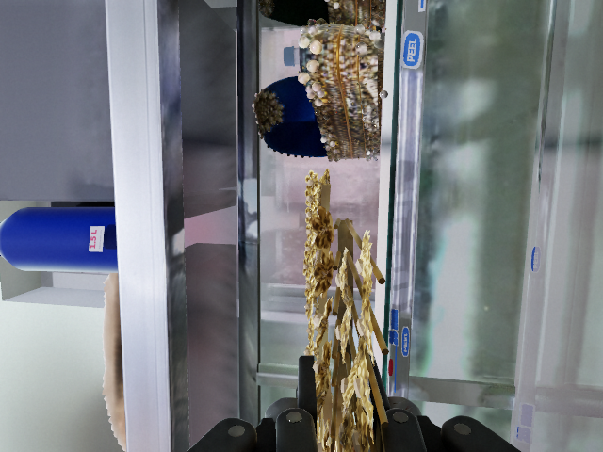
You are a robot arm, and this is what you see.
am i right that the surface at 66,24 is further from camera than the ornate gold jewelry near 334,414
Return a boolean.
true
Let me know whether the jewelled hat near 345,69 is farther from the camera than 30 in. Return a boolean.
false
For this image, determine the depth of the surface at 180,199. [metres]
0.441
